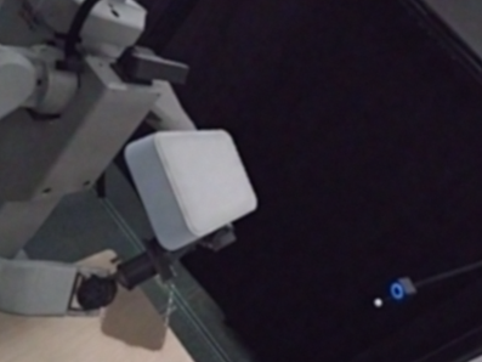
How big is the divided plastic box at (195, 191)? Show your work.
Real size ≈ 22.2 cm
Edge pixels: (171, 131), (211, 230)
Size in pixels = √((211 - 171)² + (230 - 131)²) = 107 px
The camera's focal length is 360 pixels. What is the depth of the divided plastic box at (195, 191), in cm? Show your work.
Depth = focal length × real size / size in pixels = 360 × 22.2 / 107 = 74.7 cm
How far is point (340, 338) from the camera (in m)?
2.09
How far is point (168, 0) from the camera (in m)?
2.17
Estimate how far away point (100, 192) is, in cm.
226.7
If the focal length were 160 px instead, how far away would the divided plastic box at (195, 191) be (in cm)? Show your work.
Depth = focal length × real size / size in pixels = 160 × 22.2 / 107 = 33.2 cm
